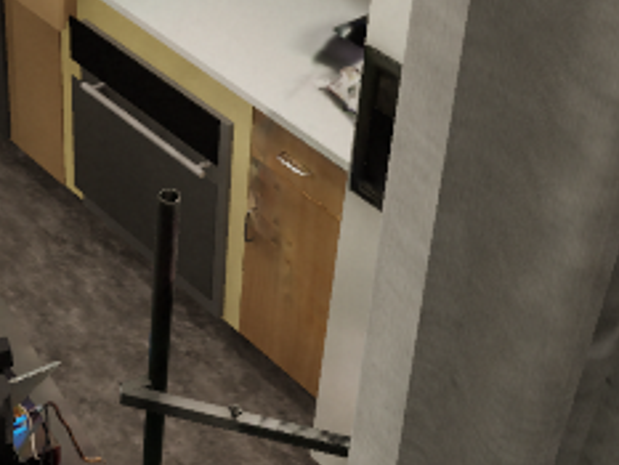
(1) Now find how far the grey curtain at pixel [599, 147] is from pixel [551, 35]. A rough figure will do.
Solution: 3 inches.
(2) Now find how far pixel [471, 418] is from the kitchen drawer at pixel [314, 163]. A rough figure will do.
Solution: 92 inches.
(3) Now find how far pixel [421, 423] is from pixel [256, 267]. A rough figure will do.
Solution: 103 inches.
